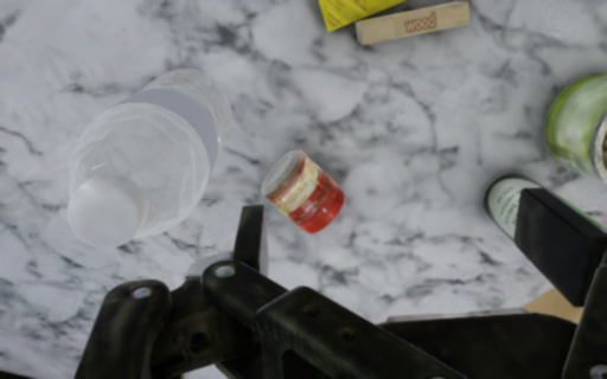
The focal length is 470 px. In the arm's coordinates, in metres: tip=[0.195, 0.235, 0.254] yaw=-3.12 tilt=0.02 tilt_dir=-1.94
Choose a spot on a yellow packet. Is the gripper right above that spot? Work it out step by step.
Yellow packet: at (336, 18)
Spot straight below the gripper: (325, 100)
Error right in the image ≈ 0.009 m
Error up in the image ≈ 0.059 m
Image right, in the arm's axes = (cos(yaw), sin(yaw)) = (cos(-3.12), sin(-3.12)) = (-1.000, -0.022)
Image up, in the arm's axes = (-sin(yaw), cos(yaw)) = (0.022, -1.000)
Move = error right · image right + error up · image up = 0.009 · (-1.000, -0.022) + 0.059 · (0.022, -1.000) = (-0.008, -0.059) m
New position = tip + move = (0.195, 0.235) + (-0.008, -0.059) = (0.187, 0.176) m
Length of the move = √((-0.008)² + (-0.059)²) = 0.060 m
Lined up (within 0.02 m)? 0.060 ≥ 0.02, so no
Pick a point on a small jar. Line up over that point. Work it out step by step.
Small jar: at (301, 192)
Spot straight below the gripper: (325, 100)
Error right in the image ≈ -0.023 m
Error up in the image ≈ -0.058 m
Image right, in the arm's axes = (cos(yaw), sin(yaw)) = (cos(-3.12), sin(-3.12)) = (-1.000, -0.022)
Image up, in the arm's axes = (-sin(yaw), cos(yaw)) = (0.022, -1.000)
Move = error right · image right + error up · image up = -0.023 · (-1.000, -0.022) + (-0.058) · (0.022, -1.000) = (0.022, 0.059) m
New position = tip + move = (0.195, 0.235) + (0.022, 0.059) = (0.217, 0.294) m
Length of the move = √(0.022² + 0.059²) = 0.063 m
Lined up before the move (within 0.02 m)? 0.063 ≥ 0.02, so no
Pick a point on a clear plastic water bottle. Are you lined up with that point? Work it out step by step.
Clear plastic water bottle: at (160, 143)
Spot straight below the gripper: (325, 100)
Error right in the image ≈ -0.087 m
Error up in the image ≈ 0.017 m, ignoring height (the point only appears below the landing spot because of the viewpoint)
Image right, in the arm's axes = (cos(yaw), sin(yaw)) = (cos(-3.12), sin(-3.12)) = (-1.000, -0.022)
Image up, in the arm's axes = (-sin(yaw), cos(yaw)) = (0.022, -1.000)
Move = error right · image right + error up · image up = -0.087 · (-1.000, -0.022) + 0.017 · (0.022, -1.000) = (0.087, -0.015) m
New position = tip + move = (0.195, 0.235) + (0.087, -0.015) = (0.282, 0.220) m
Length of the move = √(0.087² + (-0.015)²) = 0.088 m
Lined up (within 0.02 m)? 0.088 ≥ 0.02, so no
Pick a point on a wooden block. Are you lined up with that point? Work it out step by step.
Wooden block: at (363, 29)
Spot straight below the gripper: (325, 100)
Error right in the image ≈ 0.025 m
Error up in the image ≈ 0.051 m
Image right, in the arm's axes = (cos(yaw), sin(yaw)) = (cos(-3.12), sin(-3.12)) = (-1.000, -0.022)
Image up, in the arm's axes = (-sin(yaw), cos(yaw)) = (0.022, -1.000)
Move = error right · image right + error up · image up = 0.025 · (-1.000, -0.022) + 0.051 · (0.022, -1.000) = (-0.024, -0.052) m
New position = tip + move = (0.195, 0.235) + (-0.024, -0.052) = (0.171, 0.183) m
Length of the move = √((-0.024)² + (-0.052)²) = 0.057 m
Lined up (within 0.02 m)? 0.057 ≥ 0.02, so no
